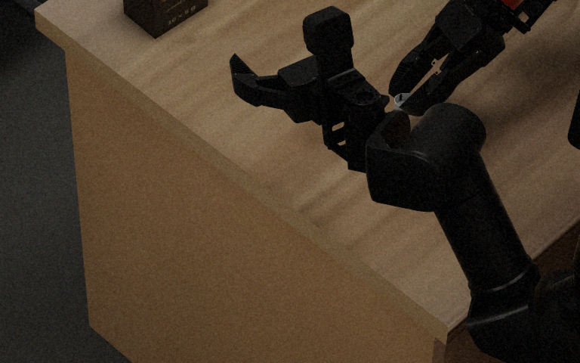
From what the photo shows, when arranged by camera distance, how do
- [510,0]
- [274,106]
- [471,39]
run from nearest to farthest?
[274,106]
[471,39]
[510,0]

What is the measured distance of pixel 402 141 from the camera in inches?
94.27

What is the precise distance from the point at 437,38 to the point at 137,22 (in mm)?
449

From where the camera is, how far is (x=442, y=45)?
2.689m

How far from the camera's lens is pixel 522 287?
2.401 meters

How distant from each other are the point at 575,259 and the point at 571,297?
4.6cm

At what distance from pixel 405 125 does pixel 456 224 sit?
0.422ft

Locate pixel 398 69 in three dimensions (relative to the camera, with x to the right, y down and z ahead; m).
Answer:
(0.140, -0.145, 2.710)

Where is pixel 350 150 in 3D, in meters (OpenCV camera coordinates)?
(0.069, -0.035, 2.396)

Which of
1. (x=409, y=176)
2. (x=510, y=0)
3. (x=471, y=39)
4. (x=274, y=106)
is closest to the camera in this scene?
(x=409, y=176)

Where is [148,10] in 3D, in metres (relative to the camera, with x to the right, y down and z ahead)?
(-0.192, -0.232, 2.842)

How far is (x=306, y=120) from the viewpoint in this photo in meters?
2.466

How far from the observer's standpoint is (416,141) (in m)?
2.314

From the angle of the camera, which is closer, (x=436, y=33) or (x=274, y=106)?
(x=274, y=106)

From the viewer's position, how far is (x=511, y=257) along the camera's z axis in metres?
2.389

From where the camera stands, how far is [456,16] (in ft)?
8.733

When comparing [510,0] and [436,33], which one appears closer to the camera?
[436,33]

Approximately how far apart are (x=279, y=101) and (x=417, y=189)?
23.7 centimetres

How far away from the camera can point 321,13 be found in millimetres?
2374

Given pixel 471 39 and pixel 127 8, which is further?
pixel 127 8

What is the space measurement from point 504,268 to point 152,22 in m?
0.708

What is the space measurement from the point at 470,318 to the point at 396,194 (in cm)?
17.8

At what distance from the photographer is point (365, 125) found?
2366 millimetres
